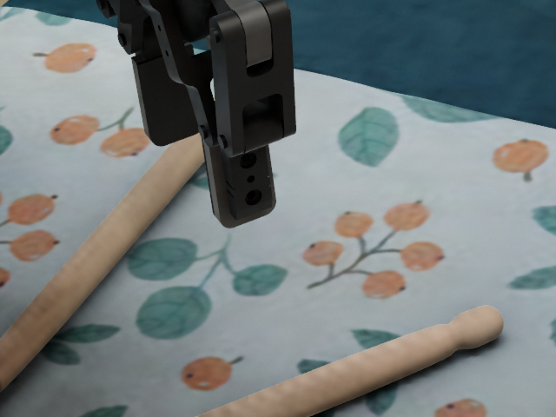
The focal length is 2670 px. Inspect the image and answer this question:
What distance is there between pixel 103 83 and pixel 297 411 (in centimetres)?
27.8

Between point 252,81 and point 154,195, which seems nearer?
point 252,81

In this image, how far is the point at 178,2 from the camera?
0.895 meters

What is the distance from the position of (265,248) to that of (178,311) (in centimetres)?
5.3

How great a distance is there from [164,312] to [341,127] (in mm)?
147

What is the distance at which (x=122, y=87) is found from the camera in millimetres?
1263

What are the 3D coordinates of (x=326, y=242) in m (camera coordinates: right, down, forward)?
(0.021, 0.015, 1.146)

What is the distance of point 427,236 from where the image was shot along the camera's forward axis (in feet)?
3.744

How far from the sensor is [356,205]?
3.823 ft

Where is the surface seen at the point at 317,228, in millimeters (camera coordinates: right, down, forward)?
(17, 9, 1155)

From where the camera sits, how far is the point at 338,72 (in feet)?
4.113

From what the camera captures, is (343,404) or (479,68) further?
(479,68)

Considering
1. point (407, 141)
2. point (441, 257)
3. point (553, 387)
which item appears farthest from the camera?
point (407, 141)

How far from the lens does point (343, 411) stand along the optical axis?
105.5 centimetres

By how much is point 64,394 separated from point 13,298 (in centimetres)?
7.2

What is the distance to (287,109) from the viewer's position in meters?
0.894

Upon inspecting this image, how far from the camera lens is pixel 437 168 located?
118.1 centimetres
